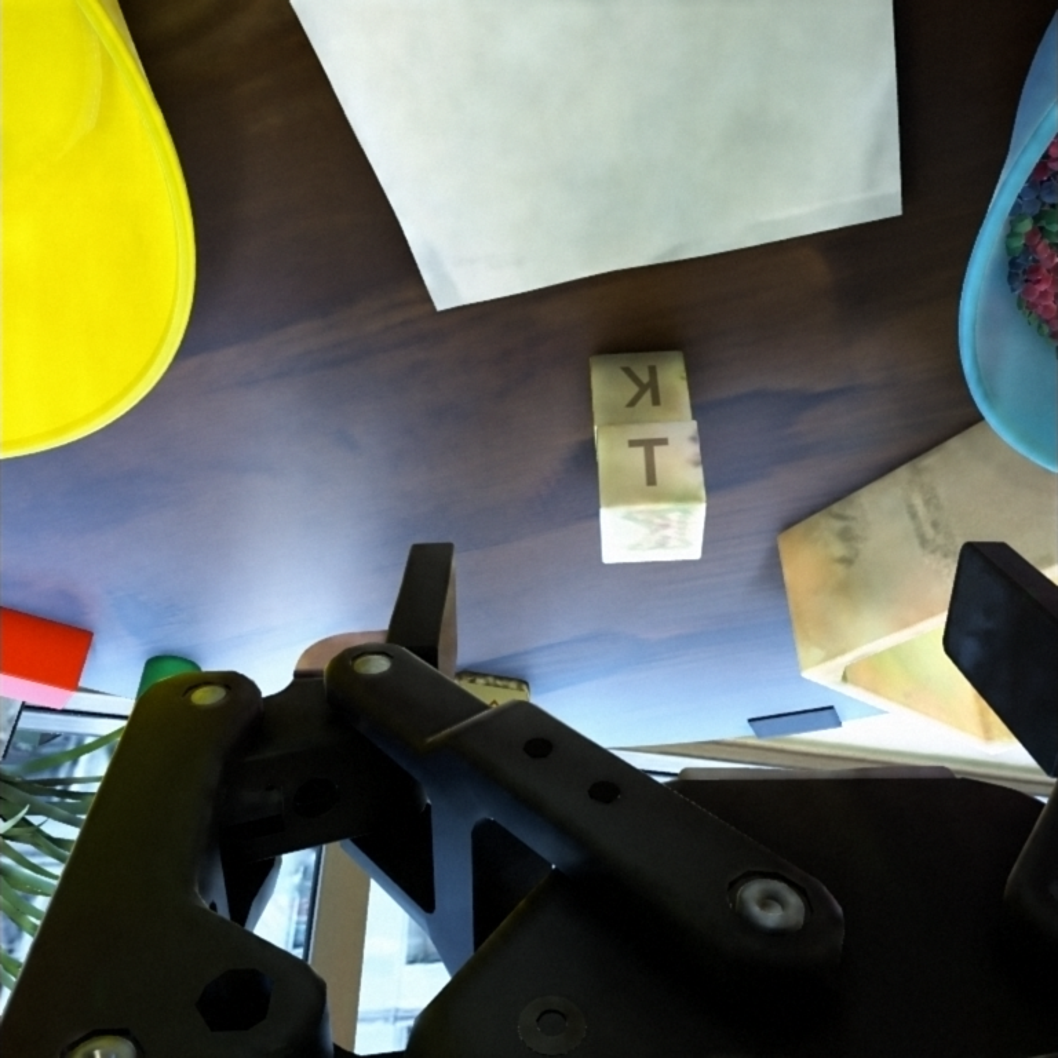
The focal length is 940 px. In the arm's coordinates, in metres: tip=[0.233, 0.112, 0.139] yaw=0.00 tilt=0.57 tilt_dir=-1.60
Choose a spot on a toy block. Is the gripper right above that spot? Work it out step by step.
Toy block: at (635, 521)
Going straight down, the gripper lands at: (649, 174)
Error right in the image ~ 0.002 m
Error up in the image ~ -0.073 m
Image right, in the arm's axes = (cos(yaw), sin(yaw)) = (cos(0.00), sin(0.00)) = (1.000, 0.000)
Image up, in the arm's axes = (-sin(yaw), cos(yaw)) = (0.000, 1.000)
Move = error right * image right + error up * image up = 0.002 * (1.000, 0.000) + (-0.073) * (0.000, 1.000) = (0.002, -0.073) m
Target = tip + move = (0.233, 0.112) + (0.002, -0.073) = (0.235, 0.039) m
Distance to move = sqrt(0.002**2 + (-0.073)**2) = 0.073 m
Lined up (within 0.02 m)? 0.073 >= 0.02, so no
